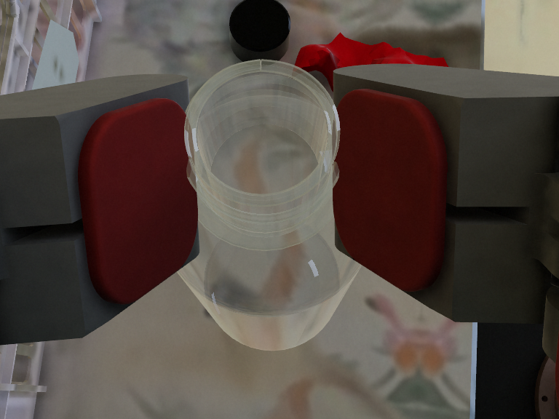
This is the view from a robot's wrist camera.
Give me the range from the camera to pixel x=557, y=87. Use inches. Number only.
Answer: 4.2
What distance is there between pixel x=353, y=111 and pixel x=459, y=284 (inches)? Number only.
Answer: 1.3
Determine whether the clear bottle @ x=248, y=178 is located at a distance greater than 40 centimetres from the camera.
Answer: no
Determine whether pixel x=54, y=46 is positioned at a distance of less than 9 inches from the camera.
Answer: no
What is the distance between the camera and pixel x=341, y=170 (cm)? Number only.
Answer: 13.0
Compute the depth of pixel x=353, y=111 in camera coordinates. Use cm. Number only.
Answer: 12.3
